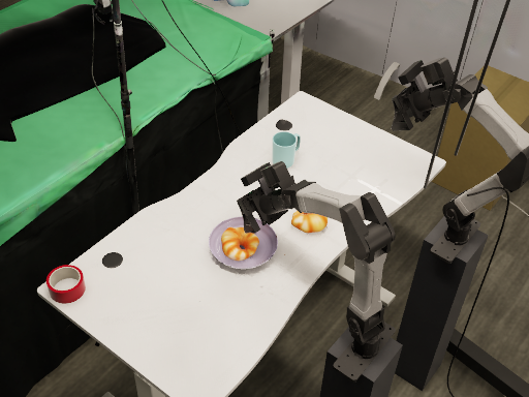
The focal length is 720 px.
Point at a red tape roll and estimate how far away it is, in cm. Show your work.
Pixel: (64, 274)
Endpoints: (61, 265), (70, 302)
Size in pixels = sqrt((70 - 61)^2 + (302 - 265)^2) = 38 px
True size ≈ 10.6 cm
Distance = focal length * true size / size in pixels = 720 * 10.6 / 38 = 200.8 cm
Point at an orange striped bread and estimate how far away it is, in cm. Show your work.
Pixel: (240, 238)
Endpoints: (222, 243), (259, 243)
Size in pixels = 259 - 222 = 37 px
True size ≈ 10.7 cm
Distance = focal length * true size / size in pixels = 720 * 10.7 / 37 = 208.2 cm
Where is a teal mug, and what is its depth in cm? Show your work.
Pixel: (286, 143)
Endpoints: (271, 146), (295, 151)
Size in pixels = sqrt((295 - 271)^2 + (151 - 146)^2) = 25 px
True size ≈ 7.6 cm
Distance = focal length * true size / size in pixels = 720 * 7.6 / 25 = 218.9 cm
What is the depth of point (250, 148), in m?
2.386
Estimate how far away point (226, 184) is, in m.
2.258
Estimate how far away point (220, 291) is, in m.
1.957
